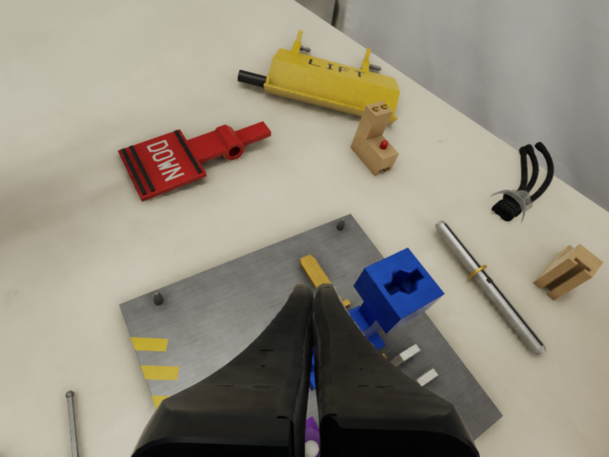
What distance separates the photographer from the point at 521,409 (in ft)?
1.00

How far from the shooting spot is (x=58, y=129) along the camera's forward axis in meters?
0.38

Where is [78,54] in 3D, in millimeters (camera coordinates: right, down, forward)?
(-269, -208, 455)

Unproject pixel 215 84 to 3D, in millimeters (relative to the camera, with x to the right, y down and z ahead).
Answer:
(-110, -177, 469)

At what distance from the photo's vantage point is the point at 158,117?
41.8 centimetres

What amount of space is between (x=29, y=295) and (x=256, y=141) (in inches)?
9.59

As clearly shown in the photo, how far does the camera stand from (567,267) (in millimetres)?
345

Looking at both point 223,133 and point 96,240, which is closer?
point 96,240

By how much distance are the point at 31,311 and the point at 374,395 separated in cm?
30.5

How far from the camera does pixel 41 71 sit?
0.43 m

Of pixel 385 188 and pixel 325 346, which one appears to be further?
pixel 385 188

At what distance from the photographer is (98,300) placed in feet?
0.96

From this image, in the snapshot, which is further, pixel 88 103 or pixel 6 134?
pixel 88 103

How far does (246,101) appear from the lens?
1.514ft

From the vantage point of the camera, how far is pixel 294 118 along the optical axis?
1.510ft

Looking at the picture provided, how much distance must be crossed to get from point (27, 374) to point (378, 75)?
50.1 cm

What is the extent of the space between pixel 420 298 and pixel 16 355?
0.27 metres
